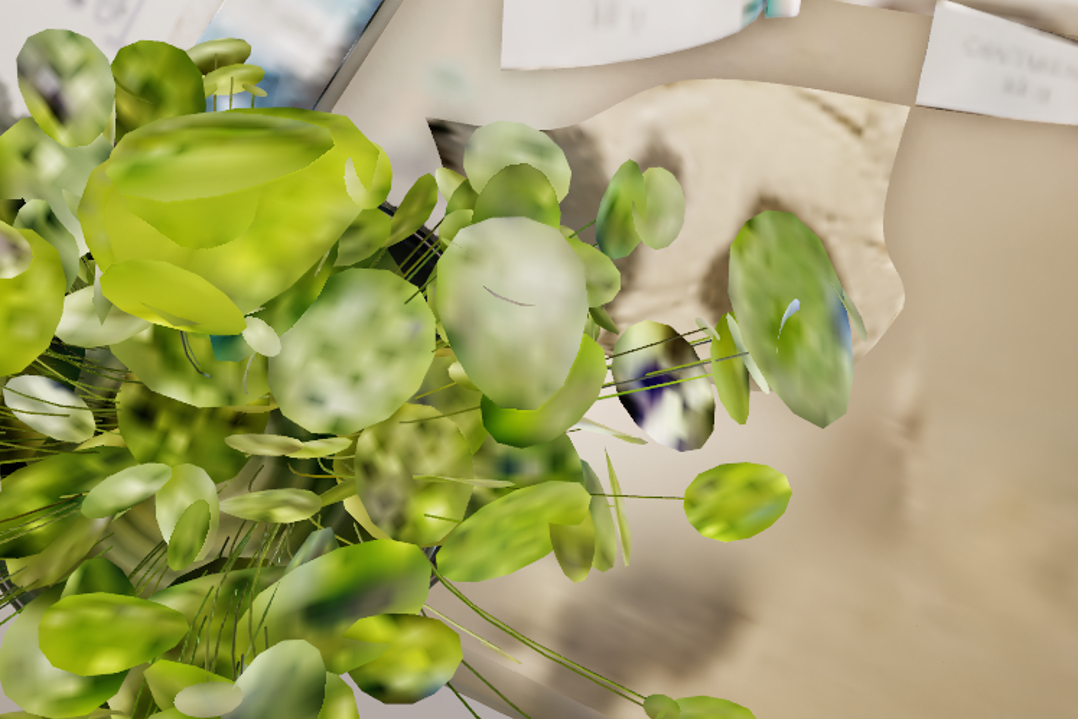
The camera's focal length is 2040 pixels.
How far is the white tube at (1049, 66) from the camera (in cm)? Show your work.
Real span: about 3.0 cm
Opposite edges: (1038, 121), (1056, 34)
Span in pixels = sqrt((1056 - 1038)^2 + (121 - 34)^2) = 89 px
Depth = focal length * real span / span in pixels = 2040 * 3.0 / 89 = 68.8 cm
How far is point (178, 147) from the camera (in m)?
0.396
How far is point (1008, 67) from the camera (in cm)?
68.1
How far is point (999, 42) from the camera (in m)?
0.680
